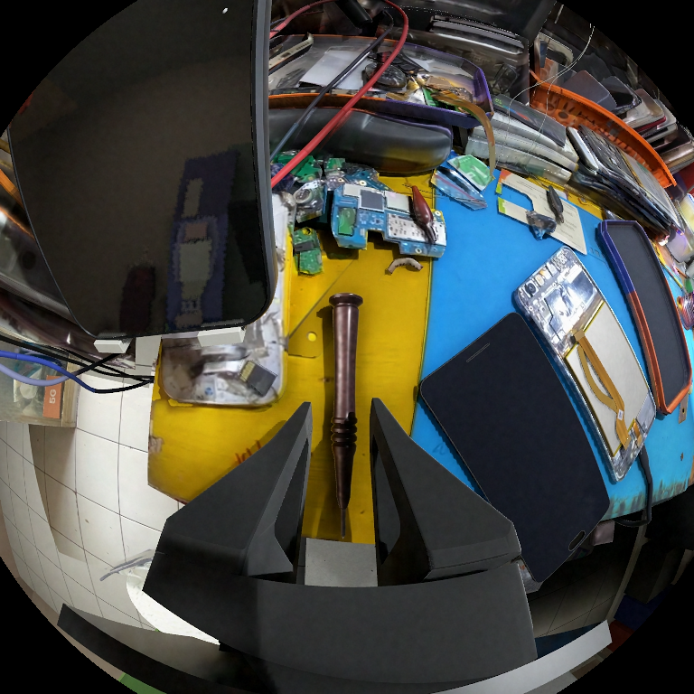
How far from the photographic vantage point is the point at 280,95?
0.122 m

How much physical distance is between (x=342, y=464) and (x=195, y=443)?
3.11 inches

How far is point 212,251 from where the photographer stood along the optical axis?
0.061m

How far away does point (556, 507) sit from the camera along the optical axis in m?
0.112

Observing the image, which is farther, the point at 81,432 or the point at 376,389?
the point at 81,432

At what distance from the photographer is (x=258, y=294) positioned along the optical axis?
0.072 metres

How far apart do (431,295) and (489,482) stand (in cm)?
10.3

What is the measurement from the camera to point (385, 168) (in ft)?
0.518

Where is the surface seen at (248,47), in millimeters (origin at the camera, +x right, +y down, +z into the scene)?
(-18, -55, 28)

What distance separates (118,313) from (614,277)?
1.023 ft

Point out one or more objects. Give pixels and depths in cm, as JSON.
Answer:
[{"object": "phone screen", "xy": [536, 489], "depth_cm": 11.5}, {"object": "parts tray", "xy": [469, 75], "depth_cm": 13.0}, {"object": "brown screwdriver", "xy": [343, 328], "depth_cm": 12.7}]

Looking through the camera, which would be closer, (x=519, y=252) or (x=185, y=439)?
(x=185, y=439)

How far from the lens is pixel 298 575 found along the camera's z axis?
0.672 meters

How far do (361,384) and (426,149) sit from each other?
0.492 ft

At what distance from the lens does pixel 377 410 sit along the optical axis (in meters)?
0.095

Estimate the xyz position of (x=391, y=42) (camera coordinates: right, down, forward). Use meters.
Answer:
(0.034, -0.234, 0.120)

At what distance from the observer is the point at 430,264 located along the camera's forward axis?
0.148 metres

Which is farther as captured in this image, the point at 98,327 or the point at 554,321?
the point at 554,321
